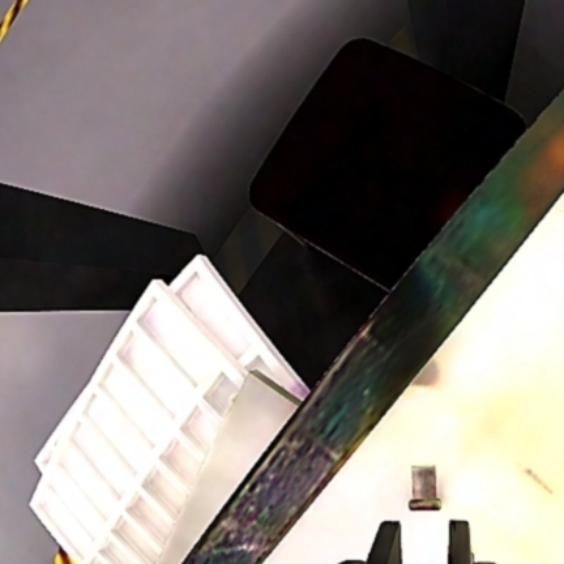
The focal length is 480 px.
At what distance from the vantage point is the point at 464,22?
0.582 meters

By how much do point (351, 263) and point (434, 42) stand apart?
41.1 cm

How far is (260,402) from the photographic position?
60.8 cm

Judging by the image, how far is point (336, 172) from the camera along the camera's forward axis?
612 millimetres

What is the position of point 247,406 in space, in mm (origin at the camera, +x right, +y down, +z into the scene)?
(-49, 159, 615)

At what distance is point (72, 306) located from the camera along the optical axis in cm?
83.1

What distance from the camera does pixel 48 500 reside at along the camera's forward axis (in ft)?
2.660

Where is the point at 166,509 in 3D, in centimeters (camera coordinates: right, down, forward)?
(-20.1, 34.5, 69.5)

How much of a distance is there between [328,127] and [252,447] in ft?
1.411

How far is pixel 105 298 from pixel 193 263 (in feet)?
0.907

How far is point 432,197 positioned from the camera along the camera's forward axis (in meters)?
0.565

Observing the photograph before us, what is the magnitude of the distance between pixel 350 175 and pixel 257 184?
12.8cm

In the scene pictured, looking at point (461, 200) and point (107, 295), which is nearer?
point (461, 200)

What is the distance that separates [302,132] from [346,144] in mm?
66

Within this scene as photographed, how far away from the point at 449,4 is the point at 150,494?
824 millimetres

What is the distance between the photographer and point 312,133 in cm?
62.8

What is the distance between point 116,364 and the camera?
2.389ft

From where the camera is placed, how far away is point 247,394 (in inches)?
24.23

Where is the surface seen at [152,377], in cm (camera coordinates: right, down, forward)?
(-20.4, 13.9, 71.8)
